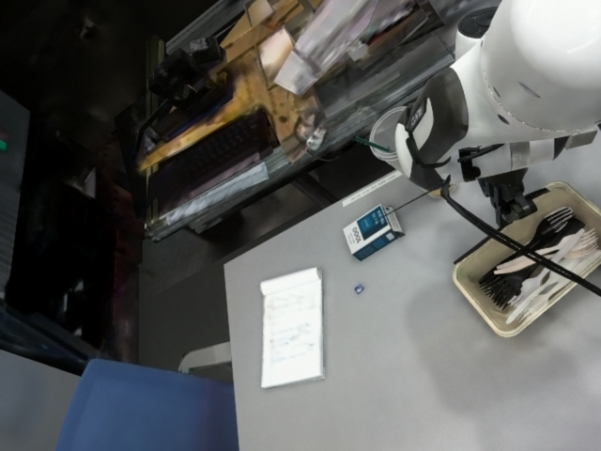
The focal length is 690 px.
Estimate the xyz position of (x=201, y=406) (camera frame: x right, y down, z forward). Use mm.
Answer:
(-208, 379, 1448)

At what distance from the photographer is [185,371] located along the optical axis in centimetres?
144.3

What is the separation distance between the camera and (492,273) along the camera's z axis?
1064 millimetres

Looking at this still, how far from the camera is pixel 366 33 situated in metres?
1.375

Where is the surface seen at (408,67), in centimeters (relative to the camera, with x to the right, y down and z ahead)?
(21.8, -31.7, 138.7)

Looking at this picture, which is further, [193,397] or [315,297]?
[193,397]

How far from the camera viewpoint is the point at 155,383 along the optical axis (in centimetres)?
140.7

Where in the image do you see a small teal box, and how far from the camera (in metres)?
(360,231), 1.247 metres

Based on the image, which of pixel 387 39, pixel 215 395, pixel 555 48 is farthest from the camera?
pixel 215 395

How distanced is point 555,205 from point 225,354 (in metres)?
0.717

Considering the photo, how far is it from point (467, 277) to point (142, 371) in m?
0.699

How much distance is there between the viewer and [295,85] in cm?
143.3

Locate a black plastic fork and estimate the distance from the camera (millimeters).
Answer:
[545, 232], 1028 millimeters

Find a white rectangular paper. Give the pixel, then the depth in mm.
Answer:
(294, 332), 1254 mm

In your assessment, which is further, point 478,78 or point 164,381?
point 164,381

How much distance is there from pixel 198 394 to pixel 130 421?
0.152 m

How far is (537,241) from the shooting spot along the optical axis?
1054mm

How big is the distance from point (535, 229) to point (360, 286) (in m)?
0.316

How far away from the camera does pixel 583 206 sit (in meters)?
0.990

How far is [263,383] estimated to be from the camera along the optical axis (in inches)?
48.86
